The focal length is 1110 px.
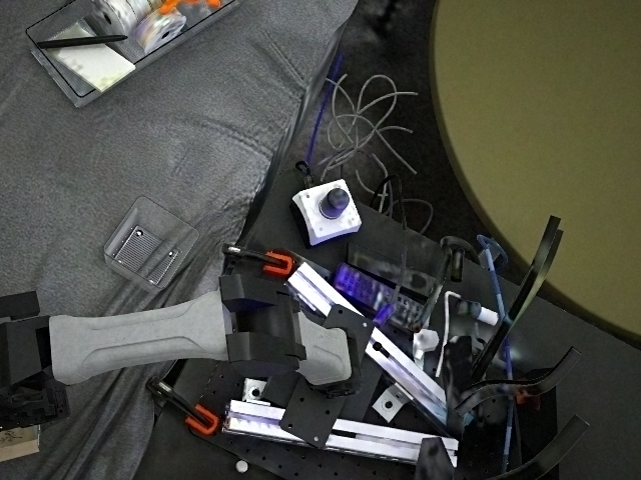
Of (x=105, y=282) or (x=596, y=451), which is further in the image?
(x=596, y=451)

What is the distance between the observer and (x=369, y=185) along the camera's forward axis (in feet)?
8.316

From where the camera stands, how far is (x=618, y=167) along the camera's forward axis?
185.9 centimetres

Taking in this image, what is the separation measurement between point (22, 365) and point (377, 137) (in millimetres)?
1563

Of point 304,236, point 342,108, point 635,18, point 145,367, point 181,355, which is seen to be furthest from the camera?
point 342,108

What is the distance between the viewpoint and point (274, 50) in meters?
1.741

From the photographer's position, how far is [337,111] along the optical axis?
2.570m

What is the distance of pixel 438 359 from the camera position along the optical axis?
1.643 metres

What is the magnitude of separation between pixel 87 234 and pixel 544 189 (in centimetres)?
73.8

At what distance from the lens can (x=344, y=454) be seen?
1.561 meters

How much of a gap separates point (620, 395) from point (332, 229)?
53.3 cm

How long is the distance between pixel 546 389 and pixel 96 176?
2.307 feet

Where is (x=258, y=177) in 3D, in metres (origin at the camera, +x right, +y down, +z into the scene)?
(-0.093, -0.094, 1.668)

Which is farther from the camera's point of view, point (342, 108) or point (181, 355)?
point (342, 108)

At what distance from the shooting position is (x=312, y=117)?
254.9cm

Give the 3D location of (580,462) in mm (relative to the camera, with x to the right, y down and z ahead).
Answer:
(393, 337, 1675)

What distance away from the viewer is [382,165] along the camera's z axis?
2511 millimetres
